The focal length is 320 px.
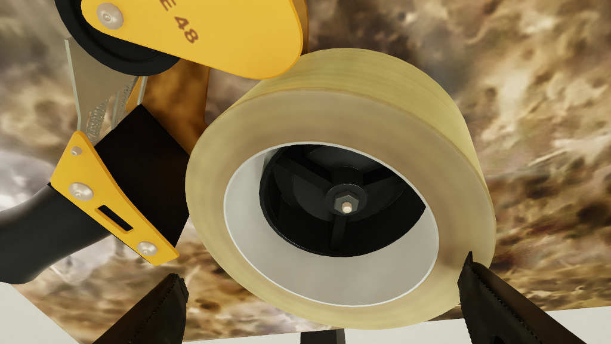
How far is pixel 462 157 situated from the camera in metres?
0.085

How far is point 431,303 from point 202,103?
13.9cm

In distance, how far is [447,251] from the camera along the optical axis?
4.07 inches

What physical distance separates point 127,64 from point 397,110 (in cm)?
8.2

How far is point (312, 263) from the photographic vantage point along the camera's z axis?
152 millimetres

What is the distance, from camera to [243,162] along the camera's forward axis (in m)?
0.106

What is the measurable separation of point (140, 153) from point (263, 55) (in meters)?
0.093

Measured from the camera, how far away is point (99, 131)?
131mm

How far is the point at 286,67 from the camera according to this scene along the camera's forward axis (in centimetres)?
9.2

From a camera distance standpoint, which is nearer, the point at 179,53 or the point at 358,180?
the point at 179,53

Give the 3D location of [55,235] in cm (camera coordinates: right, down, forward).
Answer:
(-12.4, 3.1, 15.9)

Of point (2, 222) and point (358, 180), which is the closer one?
point (358, 180)

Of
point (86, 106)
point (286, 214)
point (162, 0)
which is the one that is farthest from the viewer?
point (286, 214)

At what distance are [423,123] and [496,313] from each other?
0.051m

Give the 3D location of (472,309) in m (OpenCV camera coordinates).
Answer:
(0.048, 0.039, 0.092)

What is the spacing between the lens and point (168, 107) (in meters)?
0.167

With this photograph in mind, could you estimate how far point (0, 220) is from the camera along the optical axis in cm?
16.8

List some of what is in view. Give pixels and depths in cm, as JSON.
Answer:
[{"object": "pale yellow tape roll", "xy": [401, 139], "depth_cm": 8.7}]
